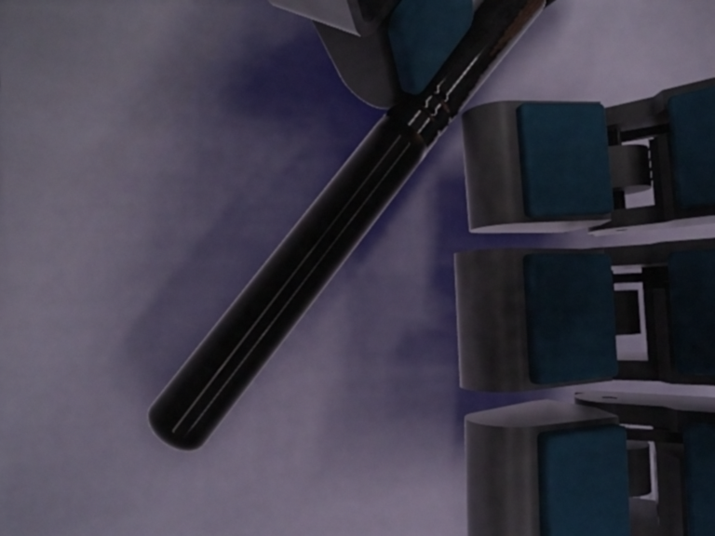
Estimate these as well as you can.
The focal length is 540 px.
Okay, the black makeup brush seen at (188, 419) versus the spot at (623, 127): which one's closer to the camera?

black makeup brush seen at (188, 419)

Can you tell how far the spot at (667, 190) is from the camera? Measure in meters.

0.108

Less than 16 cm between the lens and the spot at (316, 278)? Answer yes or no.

Yes.

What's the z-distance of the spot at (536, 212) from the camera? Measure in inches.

4.0

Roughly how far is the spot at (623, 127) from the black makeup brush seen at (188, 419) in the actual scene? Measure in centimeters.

10.7

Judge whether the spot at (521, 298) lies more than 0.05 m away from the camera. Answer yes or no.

Yes.

